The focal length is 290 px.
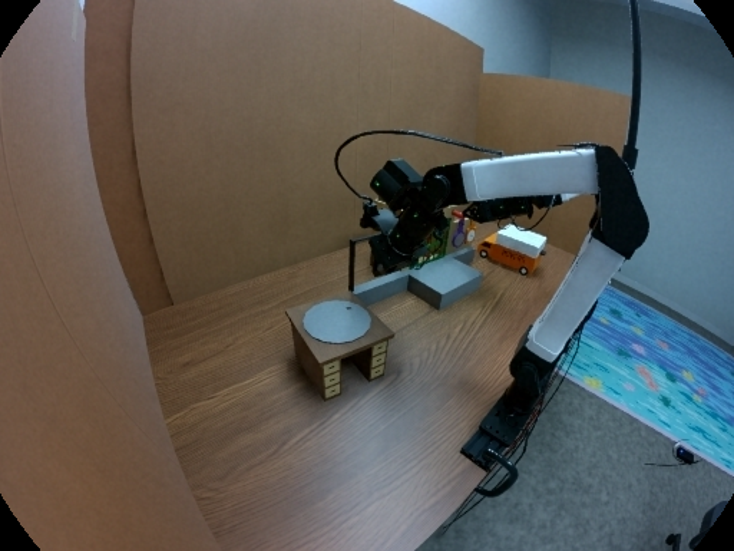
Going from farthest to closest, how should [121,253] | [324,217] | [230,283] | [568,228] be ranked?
1. [568,228]
2. [324,217]
3. [230,283]
4. [121,253]

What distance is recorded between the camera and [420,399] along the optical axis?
510mm

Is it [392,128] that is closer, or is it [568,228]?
[392,128]

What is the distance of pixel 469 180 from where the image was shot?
36.1 centimetres

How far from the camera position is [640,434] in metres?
0.967

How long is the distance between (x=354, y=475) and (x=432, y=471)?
120 mm

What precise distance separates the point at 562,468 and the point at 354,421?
1.205 m

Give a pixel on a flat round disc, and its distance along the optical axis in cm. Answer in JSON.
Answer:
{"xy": [321, 327], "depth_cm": 49.8}

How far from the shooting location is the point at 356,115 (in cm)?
86.8

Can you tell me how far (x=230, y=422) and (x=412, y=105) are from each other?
1.159 meters

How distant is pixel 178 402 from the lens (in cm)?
44.7

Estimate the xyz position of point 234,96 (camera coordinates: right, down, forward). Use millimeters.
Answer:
(-337, -453, 598)

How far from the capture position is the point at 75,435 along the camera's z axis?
0.383 ft

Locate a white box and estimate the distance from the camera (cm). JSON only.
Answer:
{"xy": [528, 248], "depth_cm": 91.4}

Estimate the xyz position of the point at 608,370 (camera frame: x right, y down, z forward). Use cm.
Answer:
(160.4, 63.3, 141.7)

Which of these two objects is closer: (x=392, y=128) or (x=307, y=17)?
(x=307, y=17)

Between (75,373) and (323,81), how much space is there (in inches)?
35.10

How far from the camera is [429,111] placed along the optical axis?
107.8 cm

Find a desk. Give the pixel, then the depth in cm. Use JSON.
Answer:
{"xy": [327, 366], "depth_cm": 45.6}

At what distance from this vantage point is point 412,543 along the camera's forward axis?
0.278 metres
